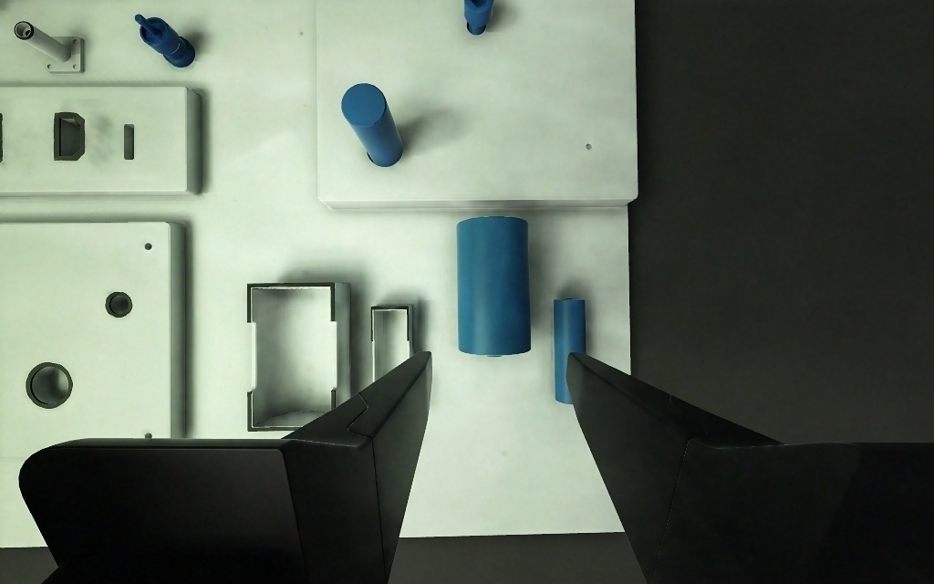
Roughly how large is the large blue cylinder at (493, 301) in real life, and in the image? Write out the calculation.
Actual size ≈ 5.8 cm
Opposite edges: (492, 216), (494, 356)
Size in pixels = sqrt((494 - 492)^2 + (356 - 216)^2) = 140 px
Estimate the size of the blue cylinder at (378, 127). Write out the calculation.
Actual size ≈ 3.7 cm
Opposite edges: (352, 86), (398, 160)
Size in pixels = sqrt((398 - 352)^2 + (160 - 86)^2) = 87 px
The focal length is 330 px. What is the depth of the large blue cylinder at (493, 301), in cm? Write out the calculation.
Depth = focal length * actual size / size in pixels = 330 * 5.8 / 140 = 13.7 cm
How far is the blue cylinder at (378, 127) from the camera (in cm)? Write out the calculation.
Depth = focal length * actual size / size in pixels = 330 * 3.7 / 87 = 14.0 cm
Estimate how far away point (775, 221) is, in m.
0.178
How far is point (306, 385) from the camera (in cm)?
16.6
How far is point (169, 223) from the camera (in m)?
0.159
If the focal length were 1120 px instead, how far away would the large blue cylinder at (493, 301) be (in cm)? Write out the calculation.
Depth = focal length * actual size / size in pixels = 1120 * 5.8 / 140 = 46.4 cm
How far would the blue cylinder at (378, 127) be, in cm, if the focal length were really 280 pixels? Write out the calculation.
Depth = focal length * actual size / size in pixels = 280 * 3.7 / 87 = 11.9 cm
